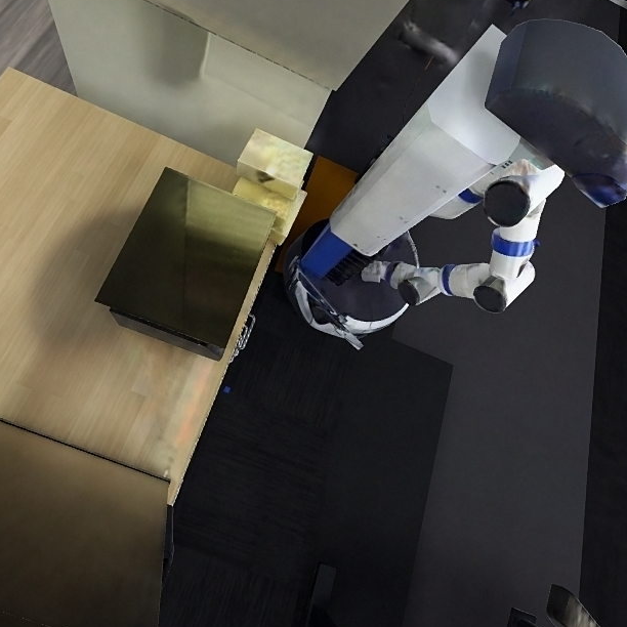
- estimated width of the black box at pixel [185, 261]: 272 millimeters
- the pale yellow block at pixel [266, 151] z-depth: 1026 millimeters
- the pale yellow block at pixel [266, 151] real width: 157 millimeters
